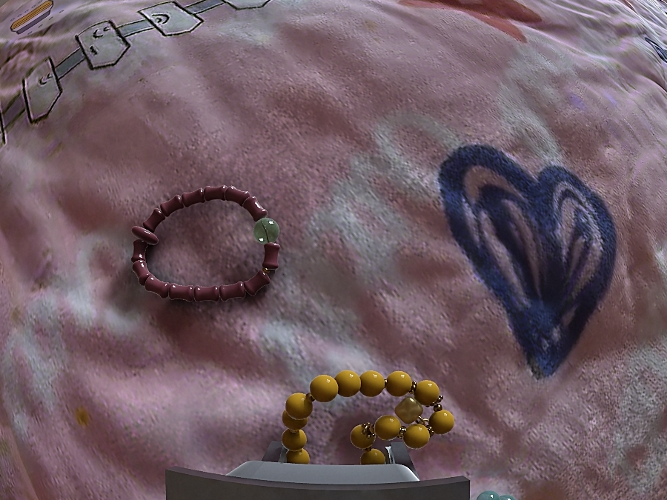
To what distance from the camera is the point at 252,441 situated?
119 millimetres

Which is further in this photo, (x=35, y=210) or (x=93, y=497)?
(x=35, y=210)

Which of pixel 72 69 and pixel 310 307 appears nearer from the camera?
pixel 310 307

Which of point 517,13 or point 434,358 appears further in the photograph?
point 517,13

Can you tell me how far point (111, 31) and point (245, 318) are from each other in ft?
0.845

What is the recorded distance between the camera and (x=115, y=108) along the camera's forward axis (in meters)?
0.175

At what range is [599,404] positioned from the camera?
13.2cm

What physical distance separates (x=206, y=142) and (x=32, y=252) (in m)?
0.120

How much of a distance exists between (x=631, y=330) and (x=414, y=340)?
0.141m

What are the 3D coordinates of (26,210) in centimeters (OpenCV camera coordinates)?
(-18.8, -2.2, 15.1)

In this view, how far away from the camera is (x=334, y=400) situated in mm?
131

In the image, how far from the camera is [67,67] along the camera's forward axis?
0.613 feet

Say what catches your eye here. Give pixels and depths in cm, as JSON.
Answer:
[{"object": "dark red bead bracelet", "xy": [269, 235], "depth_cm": 14.4}, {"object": "yellow bead bracelet", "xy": [304, 403], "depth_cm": 9.1}, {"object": "teal bead bracelet", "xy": [491, 498], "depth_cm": 11.1}]

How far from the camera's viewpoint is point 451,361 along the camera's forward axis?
0.466ft

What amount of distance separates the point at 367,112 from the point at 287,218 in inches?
3.10

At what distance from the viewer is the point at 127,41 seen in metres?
0.195

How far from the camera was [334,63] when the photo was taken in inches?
7.70

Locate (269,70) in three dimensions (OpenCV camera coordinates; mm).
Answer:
(-41, -111, 192)
